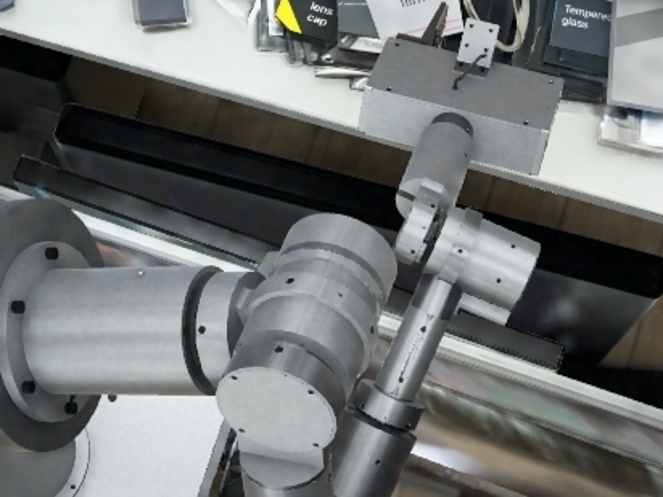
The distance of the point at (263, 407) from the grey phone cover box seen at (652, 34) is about 0.87 meters.
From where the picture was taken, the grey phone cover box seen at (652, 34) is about 1.70 meters away.
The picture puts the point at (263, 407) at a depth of 0.97 meters.
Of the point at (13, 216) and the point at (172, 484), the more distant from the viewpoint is the point at (172, 484).
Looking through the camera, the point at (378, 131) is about 1.34 meters away.
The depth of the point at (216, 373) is 1.01 meters.
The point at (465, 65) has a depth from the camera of 1.36 meters.
